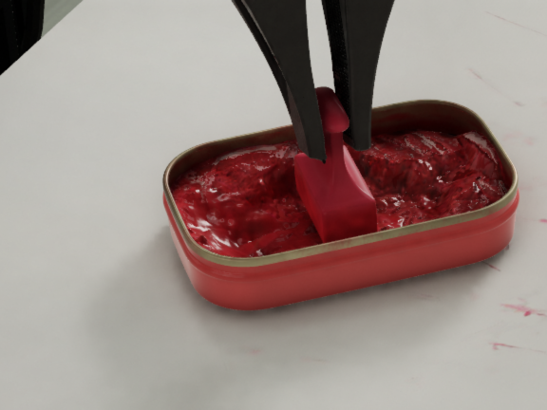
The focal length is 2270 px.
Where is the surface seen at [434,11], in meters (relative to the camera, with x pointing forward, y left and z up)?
(1.017, -0.072, 0.086)

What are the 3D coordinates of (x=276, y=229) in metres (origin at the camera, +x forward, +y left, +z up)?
(0.887, -0.001, -0.009)

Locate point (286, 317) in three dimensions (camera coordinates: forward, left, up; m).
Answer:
(0.847, -0.005, -0.042)

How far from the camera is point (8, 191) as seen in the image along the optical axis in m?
0.92

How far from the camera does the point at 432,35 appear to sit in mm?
1001

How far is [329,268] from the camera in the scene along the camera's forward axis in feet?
2.77

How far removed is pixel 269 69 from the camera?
0.99m

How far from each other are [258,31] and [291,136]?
6.5 cm

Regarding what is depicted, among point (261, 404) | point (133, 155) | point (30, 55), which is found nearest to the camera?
point (261, 404)

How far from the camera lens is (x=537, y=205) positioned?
895 mm

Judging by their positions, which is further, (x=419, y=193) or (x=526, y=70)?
(x=526, y=70)

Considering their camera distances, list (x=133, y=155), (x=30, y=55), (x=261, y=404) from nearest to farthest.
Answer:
(x=261, y=404) → (x=133, y=155) → (x=30, y=55)

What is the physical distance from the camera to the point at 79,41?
3.323 ft

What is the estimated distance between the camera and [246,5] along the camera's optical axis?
2.688ft

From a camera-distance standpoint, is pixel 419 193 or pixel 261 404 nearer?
pixel 261 404

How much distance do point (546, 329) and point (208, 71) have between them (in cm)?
22.5

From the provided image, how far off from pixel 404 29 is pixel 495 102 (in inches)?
2.79

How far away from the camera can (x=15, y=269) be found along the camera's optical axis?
0.88 meters

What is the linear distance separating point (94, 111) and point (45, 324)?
0.470 ft

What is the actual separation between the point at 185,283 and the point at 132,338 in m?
0.04

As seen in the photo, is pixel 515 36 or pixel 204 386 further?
pixel 515 36

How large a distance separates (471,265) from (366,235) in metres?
0.05

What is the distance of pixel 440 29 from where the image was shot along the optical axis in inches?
39.56
